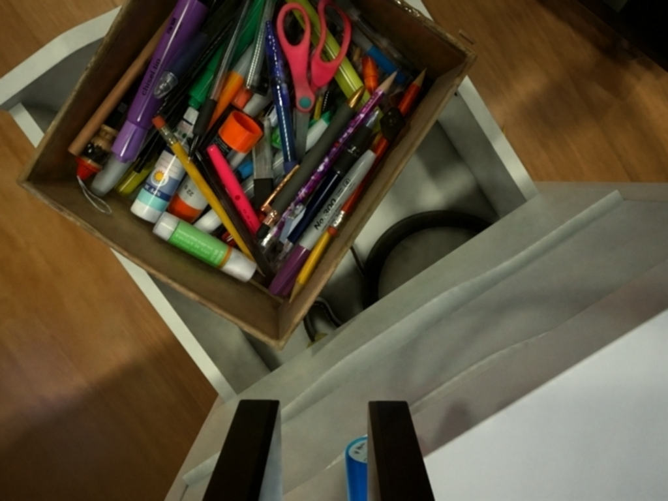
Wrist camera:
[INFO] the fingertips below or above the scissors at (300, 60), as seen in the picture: below
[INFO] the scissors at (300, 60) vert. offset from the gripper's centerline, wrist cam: 4.5 inches up
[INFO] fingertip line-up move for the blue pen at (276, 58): 1.5 inches left, 4.5 inches up
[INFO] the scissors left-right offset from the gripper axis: 0.9 inches left
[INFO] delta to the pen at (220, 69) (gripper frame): 3.0 inches left, 4.2 inches up, 12.0 inches forward
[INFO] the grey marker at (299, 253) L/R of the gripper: left
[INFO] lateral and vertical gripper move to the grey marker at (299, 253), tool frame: 1.0 inches left, 1.0 inches down
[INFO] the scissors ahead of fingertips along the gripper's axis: 12.5 inches
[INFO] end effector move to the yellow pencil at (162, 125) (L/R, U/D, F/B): 4.5 inches left, 2.7 inches up, 11.2 inches forward
